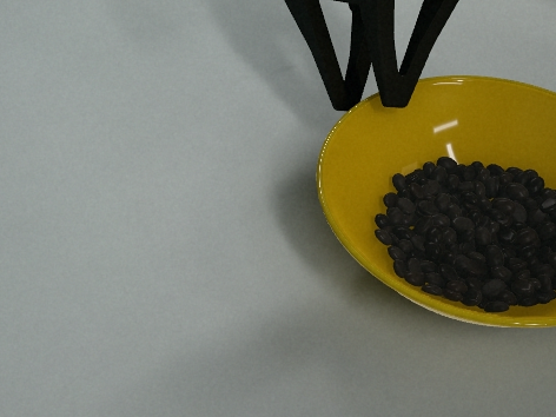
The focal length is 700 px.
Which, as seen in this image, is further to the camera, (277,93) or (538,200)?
(277,93)

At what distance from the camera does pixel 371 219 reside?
33.6cm

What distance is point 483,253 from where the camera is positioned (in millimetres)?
319

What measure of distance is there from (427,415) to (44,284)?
183 millimetres

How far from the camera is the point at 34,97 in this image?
42.7cm

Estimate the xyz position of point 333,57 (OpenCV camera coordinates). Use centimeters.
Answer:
(2.9, -7.8, 35.7)

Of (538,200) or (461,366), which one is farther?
(538,200)

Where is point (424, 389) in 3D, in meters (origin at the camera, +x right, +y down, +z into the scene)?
(0.061, 0.075, 0.289)

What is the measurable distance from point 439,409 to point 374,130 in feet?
0.452

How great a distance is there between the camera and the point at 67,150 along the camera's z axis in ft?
1.291

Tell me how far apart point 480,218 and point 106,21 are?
29.8cm

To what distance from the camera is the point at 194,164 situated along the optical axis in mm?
384

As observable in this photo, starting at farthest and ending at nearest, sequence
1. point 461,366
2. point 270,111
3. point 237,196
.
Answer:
point 270,111 → point 237,196 → point 461,366

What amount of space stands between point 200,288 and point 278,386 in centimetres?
6.3

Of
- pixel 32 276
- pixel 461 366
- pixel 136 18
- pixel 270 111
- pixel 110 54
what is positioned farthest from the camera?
pixel 136 18

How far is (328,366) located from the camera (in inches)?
11.70

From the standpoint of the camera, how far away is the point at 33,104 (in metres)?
0.422

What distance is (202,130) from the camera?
1.325ft

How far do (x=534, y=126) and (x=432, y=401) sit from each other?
15.3 cm

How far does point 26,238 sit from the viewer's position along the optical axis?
34.9 cm

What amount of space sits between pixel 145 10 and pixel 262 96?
0.132 metres

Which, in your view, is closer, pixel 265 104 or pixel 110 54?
pixel 265 104

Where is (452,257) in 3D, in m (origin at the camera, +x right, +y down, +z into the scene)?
(0.078, 0.022, 0.312)
